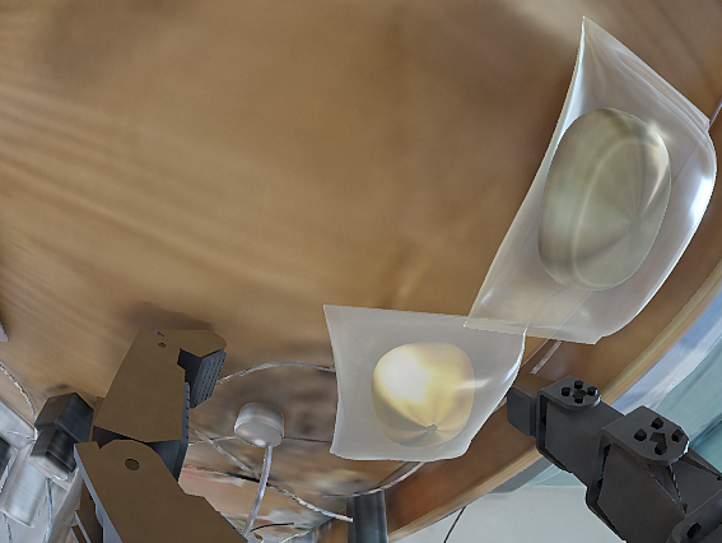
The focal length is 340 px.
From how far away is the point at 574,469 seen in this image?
3.61 inches

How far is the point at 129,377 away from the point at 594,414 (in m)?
0.142

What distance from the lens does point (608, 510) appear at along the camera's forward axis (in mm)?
70

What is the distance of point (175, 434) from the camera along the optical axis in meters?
0.060

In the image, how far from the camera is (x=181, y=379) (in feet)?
0.265

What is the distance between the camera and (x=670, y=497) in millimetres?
45

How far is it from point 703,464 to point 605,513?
1.52 inches

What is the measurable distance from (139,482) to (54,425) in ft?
0.636

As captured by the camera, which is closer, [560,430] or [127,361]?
[127,361]

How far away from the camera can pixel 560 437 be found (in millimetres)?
101

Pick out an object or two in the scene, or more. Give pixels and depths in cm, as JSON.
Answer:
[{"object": "translucent square packet", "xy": [427, 403], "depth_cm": 11.0}, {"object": "thin cord", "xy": [246, 534], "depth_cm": 14.4}]

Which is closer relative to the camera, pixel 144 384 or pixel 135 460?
pixel 135 460

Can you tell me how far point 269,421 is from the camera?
0.510 feet

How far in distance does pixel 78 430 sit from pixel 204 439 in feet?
0.305

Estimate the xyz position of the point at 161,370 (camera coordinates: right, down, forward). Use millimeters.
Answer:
(-55, 25, 79)

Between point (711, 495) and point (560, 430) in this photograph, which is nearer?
point (711, 495)

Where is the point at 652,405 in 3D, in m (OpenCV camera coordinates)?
(0.406, 0.175, 0.323)

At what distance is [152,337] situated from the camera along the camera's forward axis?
9.2 centimetres
